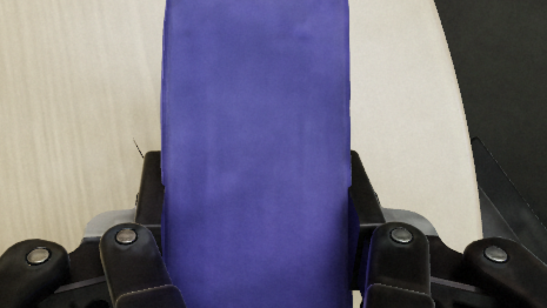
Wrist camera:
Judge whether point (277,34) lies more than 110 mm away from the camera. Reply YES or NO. YES
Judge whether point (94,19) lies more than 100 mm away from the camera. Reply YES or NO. YES
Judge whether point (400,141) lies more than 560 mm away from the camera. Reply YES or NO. NO
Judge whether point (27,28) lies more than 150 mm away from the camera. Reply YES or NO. YES
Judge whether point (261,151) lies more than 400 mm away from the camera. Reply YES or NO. NO
